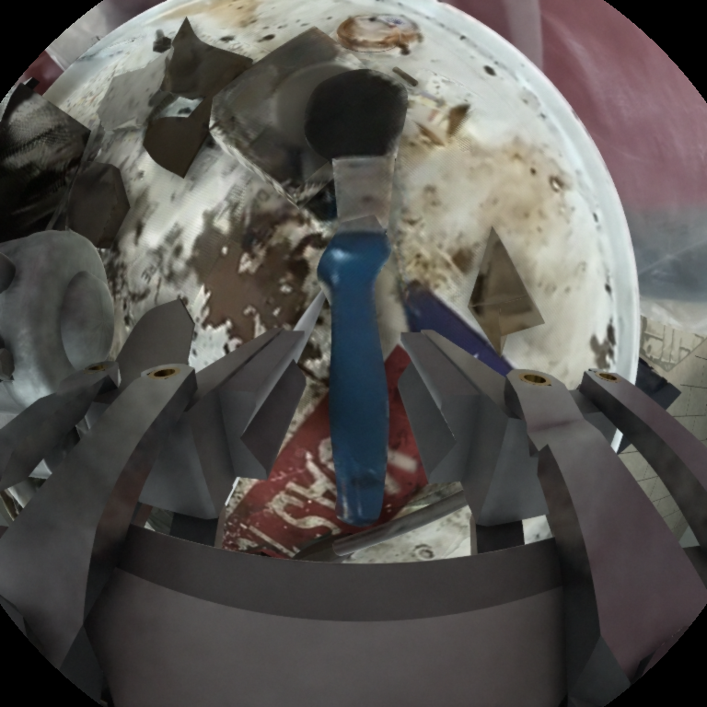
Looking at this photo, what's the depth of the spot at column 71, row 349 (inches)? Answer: Around 2.7 in
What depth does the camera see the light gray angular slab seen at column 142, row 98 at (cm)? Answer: Around 10.8 cm
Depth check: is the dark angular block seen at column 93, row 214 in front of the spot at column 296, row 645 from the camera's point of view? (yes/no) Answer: No
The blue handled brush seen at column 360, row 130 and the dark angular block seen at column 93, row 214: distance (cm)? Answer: Around 15.1 cm
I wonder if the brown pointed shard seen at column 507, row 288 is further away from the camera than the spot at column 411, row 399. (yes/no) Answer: Yes
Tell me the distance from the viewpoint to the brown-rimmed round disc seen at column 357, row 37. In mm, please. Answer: Around 103 mm
